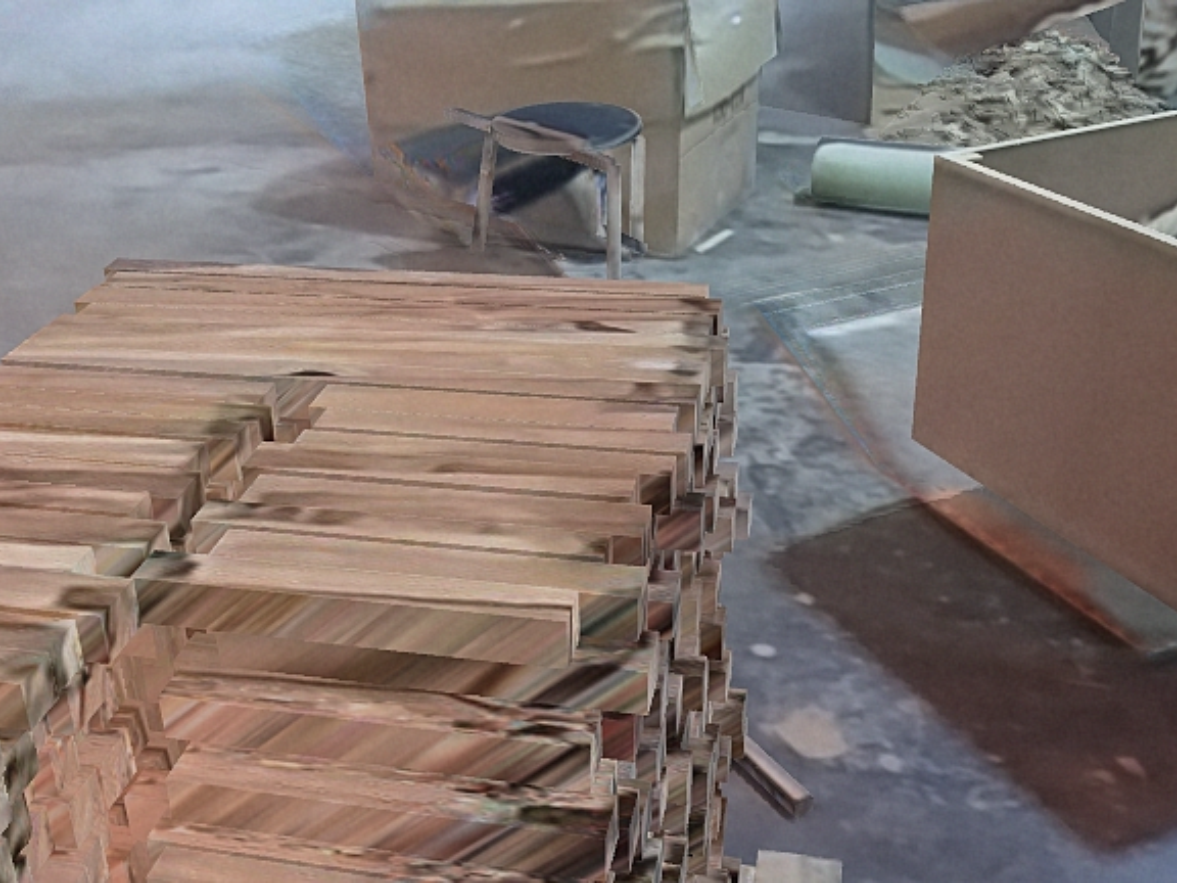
Question: To grasp the wooden plank at 276,589, what opening width is needed? Round it.
Answer: I'd put it at 4 cm.

Question: length the wooden plank at 276,589 please
Round it.
Answer: around 22 cm

Question: distance from camera to the wooden plank at 276,589? Round it.
Answer: 71 cm, roughly.

